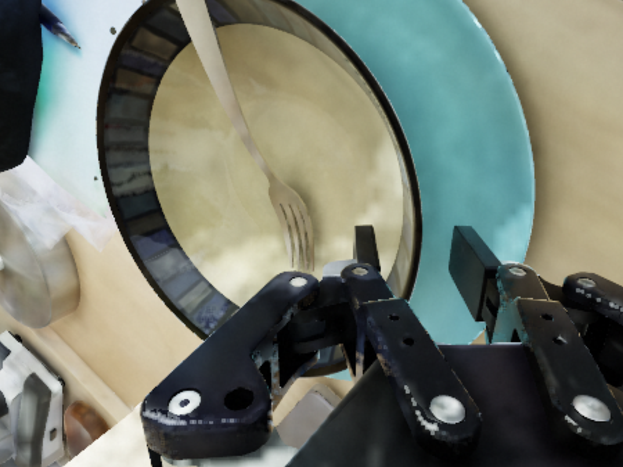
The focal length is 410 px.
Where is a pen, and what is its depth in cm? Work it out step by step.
Position in the image: (49, 17)
Opposite edges: (40, 11), (76, 47)
Apparent span = √((76 − 40)² + (47 − 11)²) = 51 px
Actual span ≈ 3.6 cm
Depth = focal length × actual span ÷ apparent span = 410 × 3.6 ÷ 51 = 28.9 cm
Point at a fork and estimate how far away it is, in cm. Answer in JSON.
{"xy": [284, 196], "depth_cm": 24.0}
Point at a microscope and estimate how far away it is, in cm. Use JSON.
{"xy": [22, 417], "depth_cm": 52.5}
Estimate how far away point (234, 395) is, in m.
0.080
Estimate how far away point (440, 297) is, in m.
0.236
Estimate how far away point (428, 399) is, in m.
0.073
